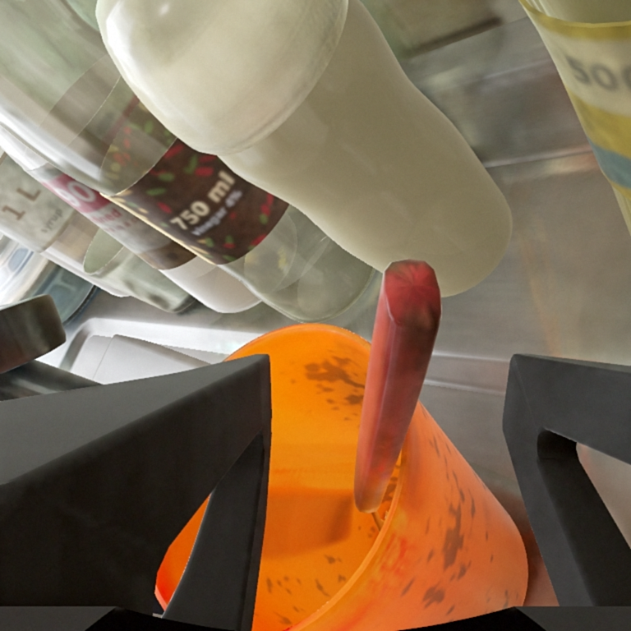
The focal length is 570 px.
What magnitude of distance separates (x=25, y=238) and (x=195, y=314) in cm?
13.4

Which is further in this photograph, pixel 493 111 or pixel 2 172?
pixel 2 172

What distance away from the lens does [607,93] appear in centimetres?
9.0

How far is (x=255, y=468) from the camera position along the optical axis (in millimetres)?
82

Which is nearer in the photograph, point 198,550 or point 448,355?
point 198,550

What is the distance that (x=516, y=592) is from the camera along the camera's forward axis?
186 mm

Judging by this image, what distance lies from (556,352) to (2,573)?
0.739 feet

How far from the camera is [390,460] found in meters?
0.111

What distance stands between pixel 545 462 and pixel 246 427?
0.045m

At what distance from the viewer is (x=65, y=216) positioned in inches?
15.82

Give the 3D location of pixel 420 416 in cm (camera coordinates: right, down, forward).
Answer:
(2.5, 2.4, 13.5)

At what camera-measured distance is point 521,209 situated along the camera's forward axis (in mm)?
261

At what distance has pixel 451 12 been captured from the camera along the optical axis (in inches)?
9.67

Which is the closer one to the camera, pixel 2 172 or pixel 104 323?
pixel 2 172

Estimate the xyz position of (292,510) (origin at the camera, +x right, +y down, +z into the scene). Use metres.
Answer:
(-0.008, 0.069, 0.202)

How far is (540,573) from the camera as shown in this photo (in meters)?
0.198
